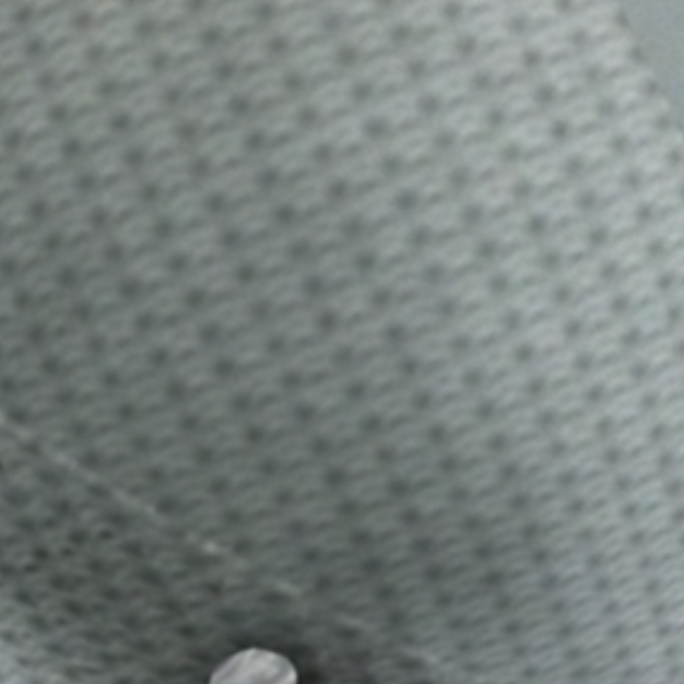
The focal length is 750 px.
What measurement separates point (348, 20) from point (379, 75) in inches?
0.50

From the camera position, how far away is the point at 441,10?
0.454 ft

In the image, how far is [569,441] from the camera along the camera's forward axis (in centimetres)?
15.9

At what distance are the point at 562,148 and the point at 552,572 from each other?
95 mm

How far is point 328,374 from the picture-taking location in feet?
0.50

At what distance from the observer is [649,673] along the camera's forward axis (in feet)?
0.57

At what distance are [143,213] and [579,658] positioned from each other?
14.8 cm

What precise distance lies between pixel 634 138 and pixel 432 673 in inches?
5.16

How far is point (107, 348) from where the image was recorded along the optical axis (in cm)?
15.0

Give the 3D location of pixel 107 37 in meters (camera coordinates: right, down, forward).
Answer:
(-0.047, -0.061, 0.137)

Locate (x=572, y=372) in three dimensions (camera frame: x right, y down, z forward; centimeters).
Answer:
(4.9, 0.7, 15.5)

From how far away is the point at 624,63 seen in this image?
14.2 centimetres

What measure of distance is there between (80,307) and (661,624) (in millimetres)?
158

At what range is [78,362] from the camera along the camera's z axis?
151 mm

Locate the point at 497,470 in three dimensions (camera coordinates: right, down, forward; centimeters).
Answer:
(3.4, 2.8, 15.9)

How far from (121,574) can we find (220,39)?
0.389 feet

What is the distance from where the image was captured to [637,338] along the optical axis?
0.506 feet

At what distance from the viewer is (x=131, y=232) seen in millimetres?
145
